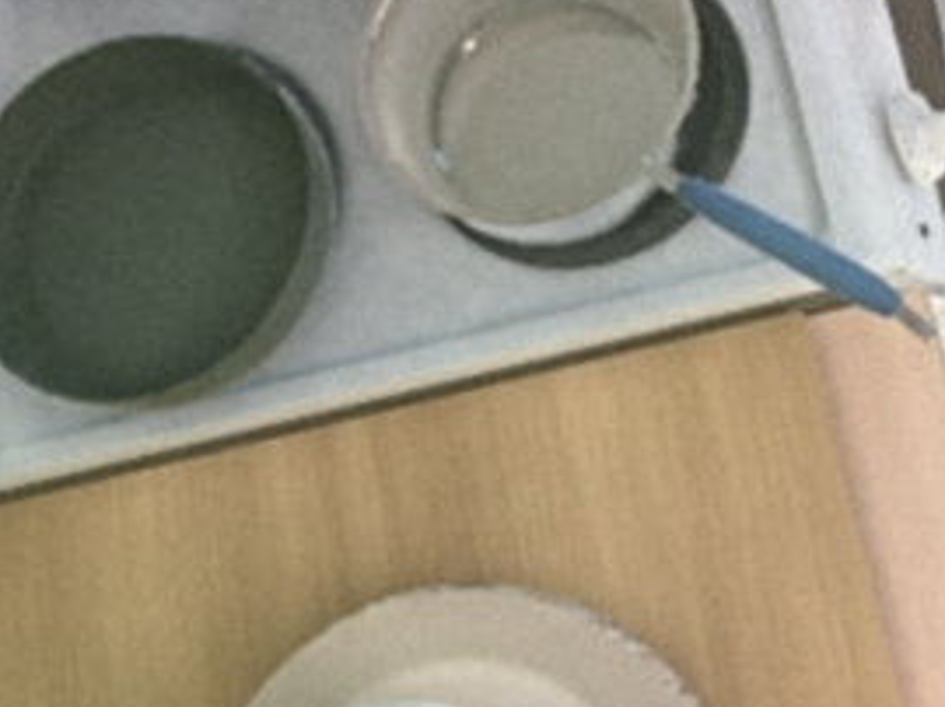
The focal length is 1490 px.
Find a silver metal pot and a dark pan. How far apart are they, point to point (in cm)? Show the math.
Silver metal pot: pixel (582, 19), depth: about 81.0 cm
Dark pan: pixel (152, 183), depth: about 81.5 cm
Offset across the image: about 25.3 cm
Depth offset = 81.5 - 81.0 = 0.5 cm
Total distance = sqrt(offset across the image^2 + depth offset^2) = sqrt(25.3^2 + 0.5^2) = 25.3 cm
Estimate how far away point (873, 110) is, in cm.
81.8
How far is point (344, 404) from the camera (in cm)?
79.9
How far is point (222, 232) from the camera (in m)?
0.801
